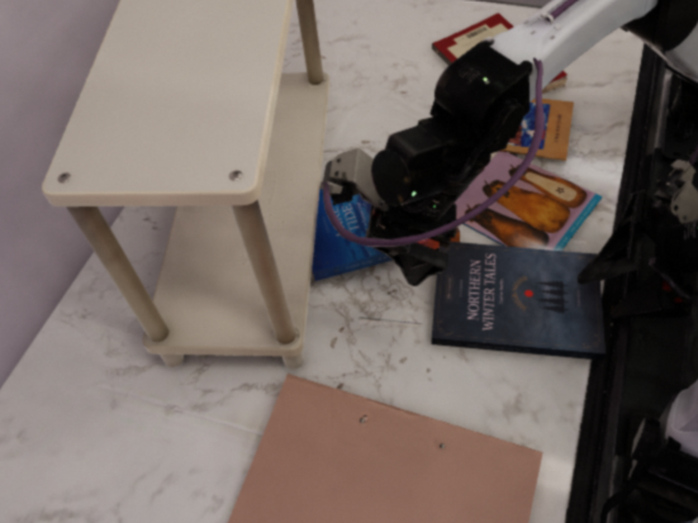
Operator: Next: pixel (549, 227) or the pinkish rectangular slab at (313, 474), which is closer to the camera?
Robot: The pinkish rectangular slab at (313, 474).
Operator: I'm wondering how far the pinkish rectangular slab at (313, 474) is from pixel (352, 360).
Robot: 15.5cm.
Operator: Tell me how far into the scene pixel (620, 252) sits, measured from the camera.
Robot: 79.9cm.
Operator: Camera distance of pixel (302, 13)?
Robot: 97.9cm.
